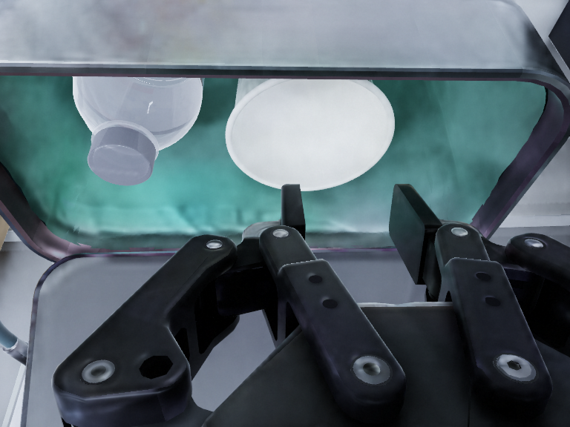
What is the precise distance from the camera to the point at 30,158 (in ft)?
0.703

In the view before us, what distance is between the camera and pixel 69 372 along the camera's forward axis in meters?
0.078

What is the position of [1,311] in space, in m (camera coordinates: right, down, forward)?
(-0.245, 0.085, 0.380)

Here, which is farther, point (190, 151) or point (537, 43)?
point (190, 151)

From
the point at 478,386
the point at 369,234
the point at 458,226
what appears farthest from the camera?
the point at 369,234

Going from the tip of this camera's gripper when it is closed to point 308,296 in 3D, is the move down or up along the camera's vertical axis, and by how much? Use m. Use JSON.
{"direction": "down", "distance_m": 0.021}

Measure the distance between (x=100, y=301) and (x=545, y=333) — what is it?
195 millimetres

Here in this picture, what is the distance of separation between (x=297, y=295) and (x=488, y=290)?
41 mm

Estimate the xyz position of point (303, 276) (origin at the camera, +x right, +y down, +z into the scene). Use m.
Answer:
(0.004, 0.014, 0.098)

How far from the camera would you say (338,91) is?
0.955 feet

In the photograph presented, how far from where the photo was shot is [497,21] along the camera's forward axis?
16.1 cm

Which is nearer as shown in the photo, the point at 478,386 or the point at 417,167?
the point at 478,386

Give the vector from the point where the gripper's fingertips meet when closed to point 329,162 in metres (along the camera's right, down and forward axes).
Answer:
(0.005, -0.028, 0.102)

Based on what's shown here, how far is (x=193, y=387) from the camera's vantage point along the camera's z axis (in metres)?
0.218

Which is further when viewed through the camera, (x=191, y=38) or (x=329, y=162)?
(x=329, y=162)

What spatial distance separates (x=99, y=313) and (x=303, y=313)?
0.168 metres

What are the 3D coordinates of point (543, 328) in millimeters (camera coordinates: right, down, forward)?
(73, 32, 124)

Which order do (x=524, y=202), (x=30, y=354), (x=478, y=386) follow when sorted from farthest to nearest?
(x=524, y=202), (x=30, y=354), (x=478, y=386)

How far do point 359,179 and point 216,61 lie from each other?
0.538 feet

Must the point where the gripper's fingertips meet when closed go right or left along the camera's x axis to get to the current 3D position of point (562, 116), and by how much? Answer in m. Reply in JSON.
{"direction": "right", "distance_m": 0.081}

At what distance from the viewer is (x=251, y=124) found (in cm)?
27.0

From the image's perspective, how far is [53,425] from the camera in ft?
0.692

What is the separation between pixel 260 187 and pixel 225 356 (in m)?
0.108

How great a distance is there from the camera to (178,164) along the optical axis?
28.9cm

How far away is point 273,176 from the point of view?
0.875 ft

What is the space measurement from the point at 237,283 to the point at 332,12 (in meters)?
0.106

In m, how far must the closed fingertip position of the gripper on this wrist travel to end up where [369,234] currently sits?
0.095
